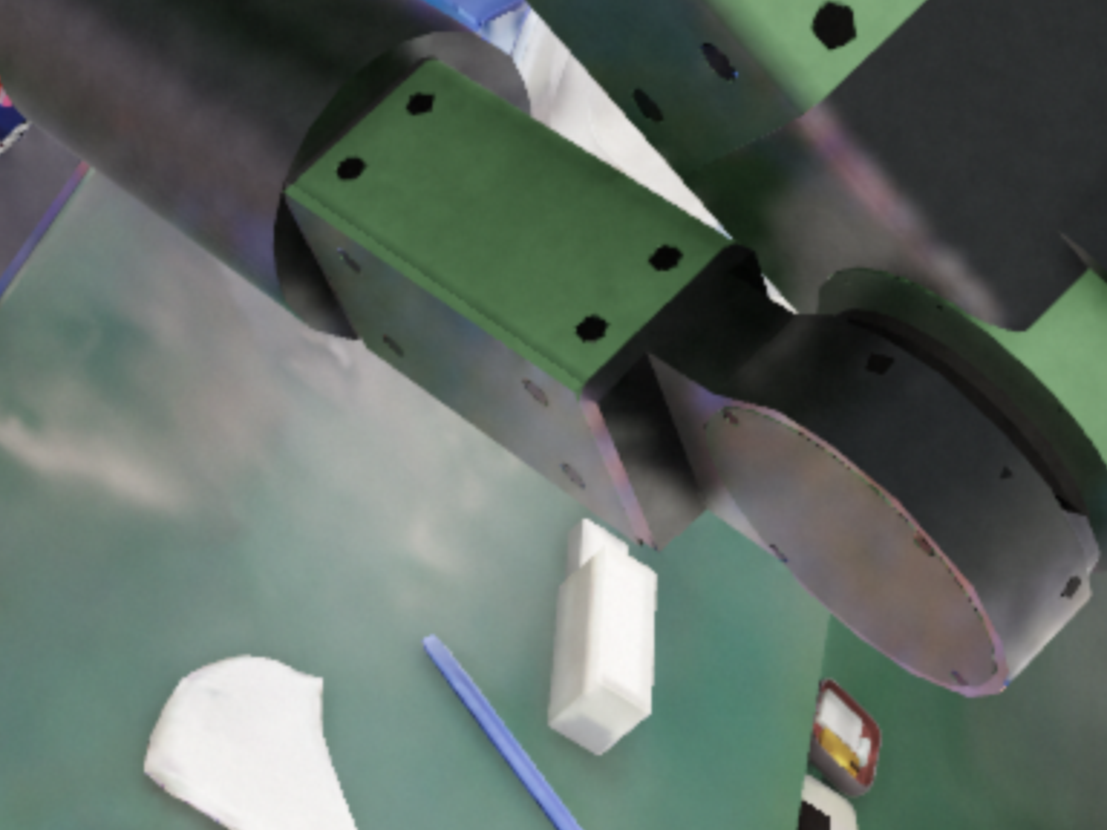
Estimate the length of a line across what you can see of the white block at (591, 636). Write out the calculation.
Physical size ≈ 4.0 cm
Opposite edges: (555, 634), (654, 641)
Apparent size = sqrt((654 - 555)^2 + (641 - 634)^2) = 99 px
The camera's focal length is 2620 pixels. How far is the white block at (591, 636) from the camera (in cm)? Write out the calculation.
Distance = focal length * physical size / apparent size = 2620 * 4.0 / 99 = 105.9 cm
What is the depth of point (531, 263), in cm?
41.7
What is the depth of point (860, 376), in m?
0.376
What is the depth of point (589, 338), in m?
0.405
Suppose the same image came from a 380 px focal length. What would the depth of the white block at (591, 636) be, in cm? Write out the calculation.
Distance = focal length * physical size / apparent size = 380 * 4.0 / 99 = 15.4 cm
